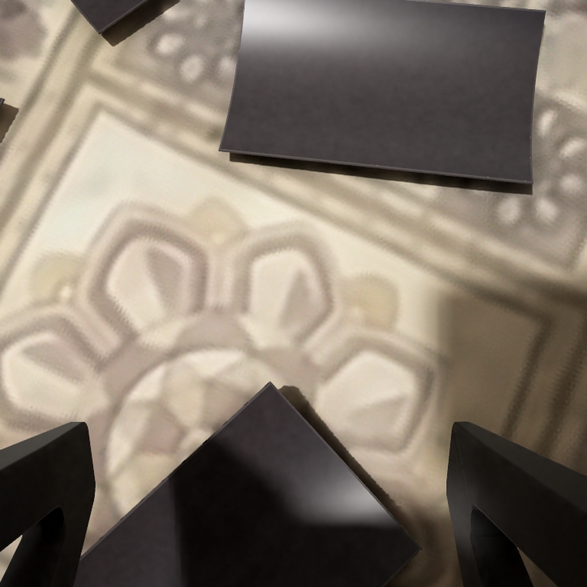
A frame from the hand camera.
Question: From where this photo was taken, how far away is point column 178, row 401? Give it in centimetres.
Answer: 16.7 centimetres

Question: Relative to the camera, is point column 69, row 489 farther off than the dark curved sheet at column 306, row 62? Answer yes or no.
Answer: no

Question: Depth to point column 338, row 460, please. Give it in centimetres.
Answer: 15.1 centimetres

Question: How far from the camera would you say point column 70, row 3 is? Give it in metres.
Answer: 0.189 metres

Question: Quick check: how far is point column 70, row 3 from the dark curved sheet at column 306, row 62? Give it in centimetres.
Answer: 7.0 centimetres

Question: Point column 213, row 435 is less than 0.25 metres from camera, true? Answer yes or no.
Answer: yes

